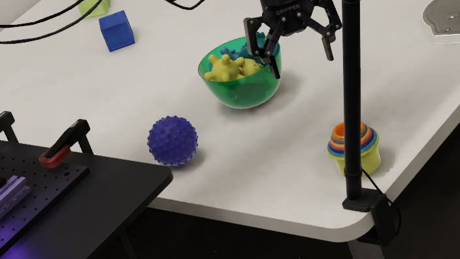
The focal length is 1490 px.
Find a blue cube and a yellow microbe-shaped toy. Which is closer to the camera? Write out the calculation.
Blue cube: at (121, 30), depth: about 295.7 cm
Yellow microbe-shaped toy: at (229, 66), depth: about 257.1 cm
Depths: 257.1 < 295.7
Answer: yellow microbe-shaped toy
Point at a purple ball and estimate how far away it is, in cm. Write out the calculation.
Location: (177, 140)
Opposite edges: (149, 134), (195, 148)
Size in pixels = sqrt((195 - 149)^2 + (148 - 134)^2) = 48 px
Real size: about 8.1 cm
Depth = focal length * real size / size in pixels = 1490 * 8.1 / 48 = 251.4 cm
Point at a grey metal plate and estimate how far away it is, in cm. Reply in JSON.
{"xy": [449, 11], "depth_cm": 268.5}
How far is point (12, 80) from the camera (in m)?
2.989
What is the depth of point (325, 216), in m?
2.281
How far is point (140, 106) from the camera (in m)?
2.748
